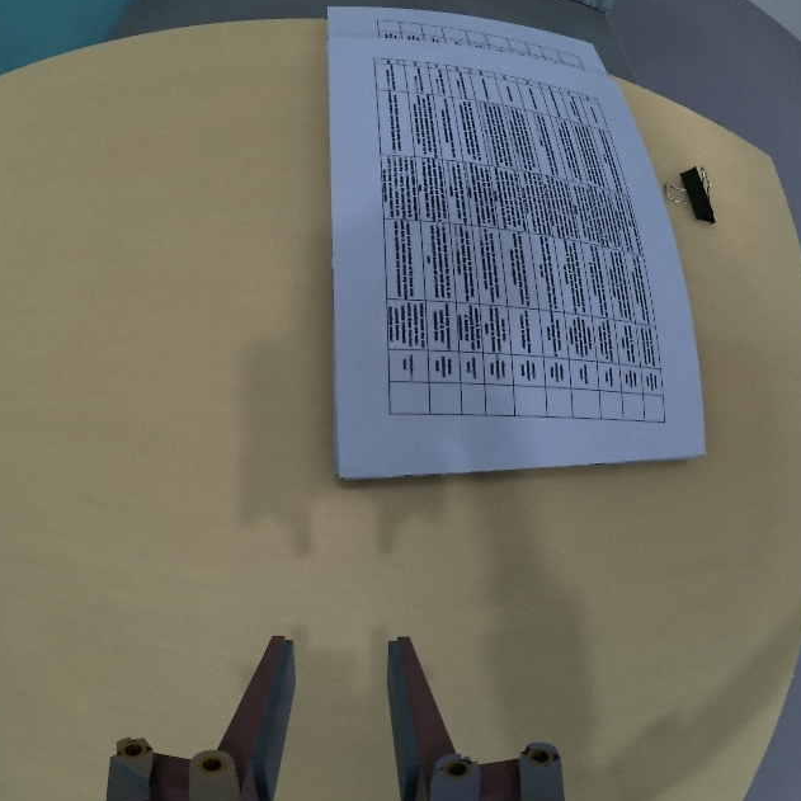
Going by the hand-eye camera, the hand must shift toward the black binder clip up.
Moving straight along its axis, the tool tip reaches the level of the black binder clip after 11.4cm.
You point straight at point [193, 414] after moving 7.7cm to the left and 8.3cm up.
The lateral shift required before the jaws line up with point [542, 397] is 9.7cm to the right.
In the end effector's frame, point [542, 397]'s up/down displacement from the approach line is 9.1cm up.
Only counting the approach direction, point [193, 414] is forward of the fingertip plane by 8.6cm.
